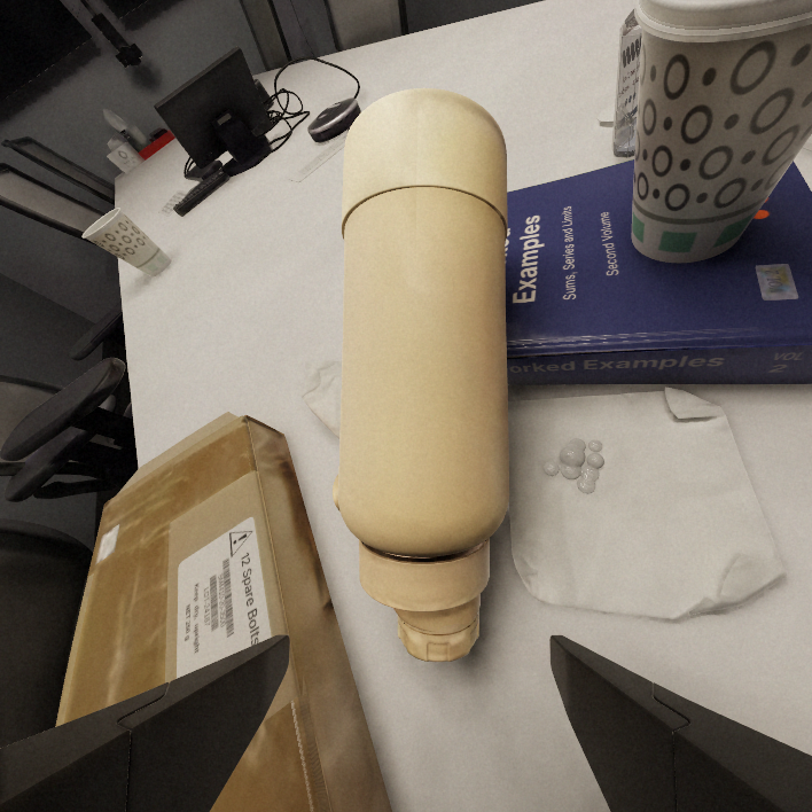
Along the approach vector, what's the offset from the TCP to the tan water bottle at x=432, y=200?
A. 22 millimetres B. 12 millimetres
A
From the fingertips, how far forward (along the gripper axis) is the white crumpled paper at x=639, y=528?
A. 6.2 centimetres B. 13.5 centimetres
A
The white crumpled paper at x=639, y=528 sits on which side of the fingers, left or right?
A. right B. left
A
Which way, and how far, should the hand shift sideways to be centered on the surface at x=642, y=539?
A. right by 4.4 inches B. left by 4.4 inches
A
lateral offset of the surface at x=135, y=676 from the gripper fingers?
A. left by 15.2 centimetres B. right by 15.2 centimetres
A
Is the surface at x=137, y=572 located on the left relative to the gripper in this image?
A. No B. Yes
B
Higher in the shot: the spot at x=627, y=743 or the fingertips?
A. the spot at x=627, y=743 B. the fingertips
B
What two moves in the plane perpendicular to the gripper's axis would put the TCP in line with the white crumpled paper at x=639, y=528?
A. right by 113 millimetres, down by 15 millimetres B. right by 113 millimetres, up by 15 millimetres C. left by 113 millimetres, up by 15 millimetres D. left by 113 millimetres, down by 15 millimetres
B
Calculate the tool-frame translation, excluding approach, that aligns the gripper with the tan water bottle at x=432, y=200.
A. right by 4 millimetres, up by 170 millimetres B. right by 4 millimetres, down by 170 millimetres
A
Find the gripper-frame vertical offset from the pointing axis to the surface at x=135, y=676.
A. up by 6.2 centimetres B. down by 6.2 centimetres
B
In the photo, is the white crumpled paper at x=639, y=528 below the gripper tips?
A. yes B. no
B
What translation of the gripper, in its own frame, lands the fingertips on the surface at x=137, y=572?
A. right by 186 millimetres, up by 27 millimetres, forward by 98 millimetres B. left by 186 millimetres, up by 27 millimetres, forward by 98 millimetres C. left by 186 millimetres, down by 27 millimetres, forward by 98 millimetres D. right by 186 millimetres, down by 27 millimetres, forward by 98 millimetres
C
